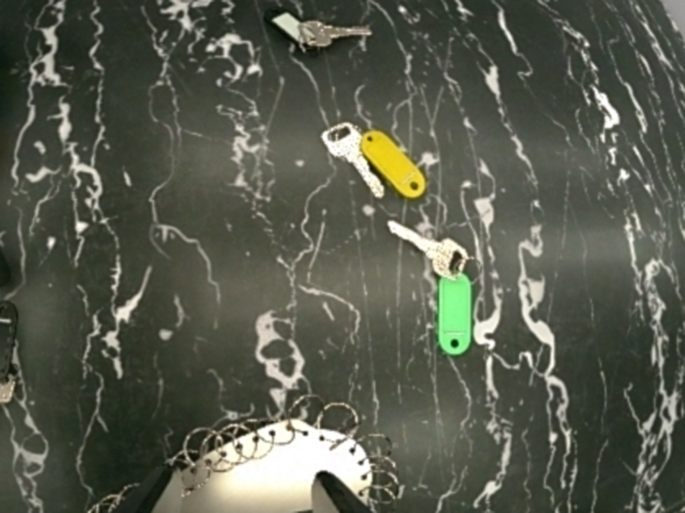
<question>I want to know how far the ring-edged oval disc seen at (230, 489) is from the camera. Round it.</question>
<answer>20 centimetres.</answer>
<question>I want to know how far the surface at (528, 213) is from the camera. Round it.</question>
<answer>29 centimetres.</answer>
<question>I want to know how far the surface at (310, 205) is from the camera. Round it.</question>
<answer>25 centimetres.</answer>
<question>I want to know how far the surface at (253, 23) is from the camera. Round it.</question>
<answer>28 centimetres.</answer>
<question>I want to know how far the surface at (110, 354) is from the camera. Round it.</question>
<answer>21 centimetres.</answer>
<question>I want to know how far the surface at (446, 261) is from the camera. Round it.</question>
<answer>26 centimetres.</answer>
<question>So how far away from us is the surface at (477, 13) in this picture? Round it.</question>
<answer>32 centimetres.</answer>
